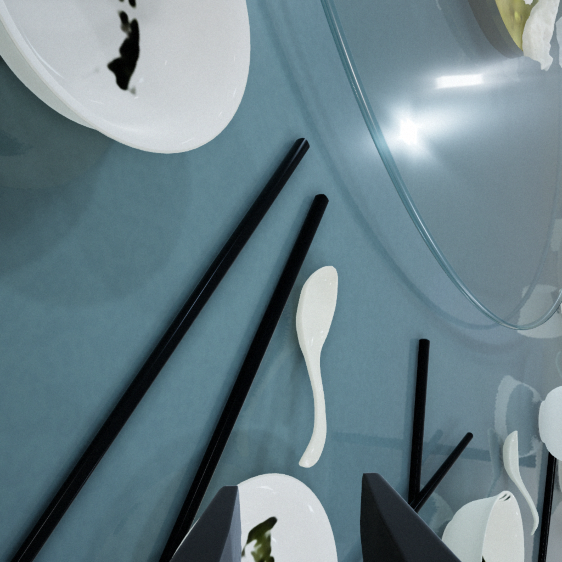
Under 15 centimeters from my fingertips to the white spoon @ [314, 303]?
Nope.

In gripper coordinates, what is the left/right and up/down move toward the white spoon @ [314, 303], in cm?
1.8 centimeters right, then 6.8 centimeters down.

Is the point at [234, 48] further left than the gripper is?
Yep.

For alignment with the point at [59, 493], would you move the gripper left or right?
Left.

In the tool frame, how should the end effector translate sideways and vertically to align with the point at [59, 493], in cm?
8.4 centimeters left, then 7.3 centimeters down.

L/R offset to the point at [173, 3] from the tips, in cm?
4.9 centimeters left.

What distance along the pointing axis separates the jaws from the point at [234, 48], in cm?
17.9 centimeters.

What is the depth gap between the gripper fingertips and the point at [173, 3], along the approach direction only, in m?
0.191 meters.

